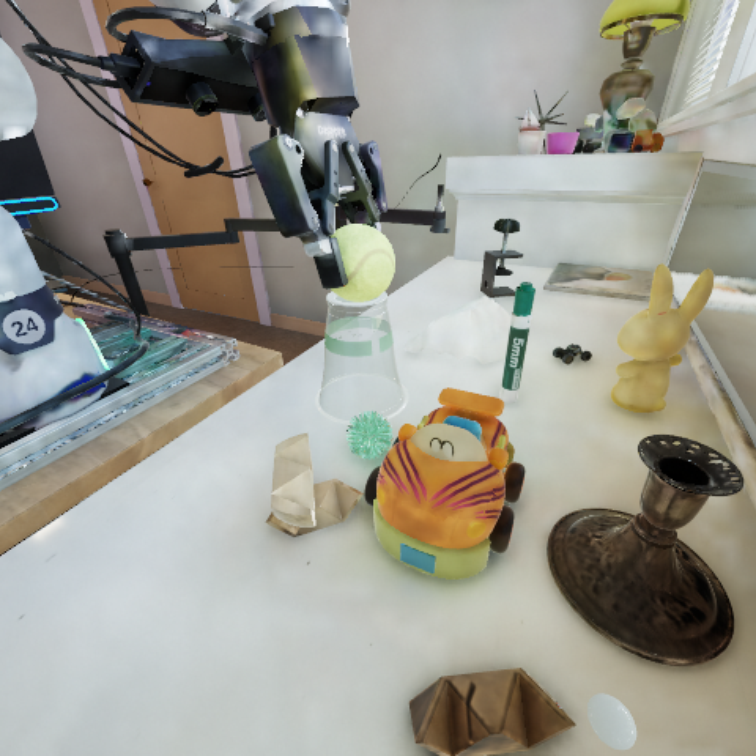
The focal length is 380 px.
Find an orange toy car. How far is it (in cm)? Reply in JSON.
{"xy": [437, 485], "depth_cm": 21.9}
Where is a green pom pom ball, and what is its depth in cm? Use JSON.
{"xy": [359, 443], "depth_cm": 30.2}
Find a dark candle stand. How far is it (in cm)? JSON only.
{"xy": [616, 597], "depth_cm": 20.3}
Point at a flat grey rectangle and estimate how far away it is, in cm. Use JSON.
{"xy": [578, 279], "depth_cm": 70.7}
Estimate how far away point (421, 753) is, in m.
0.161
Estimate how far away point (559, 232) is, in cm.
80.5
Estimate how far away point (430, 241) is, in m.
2.047
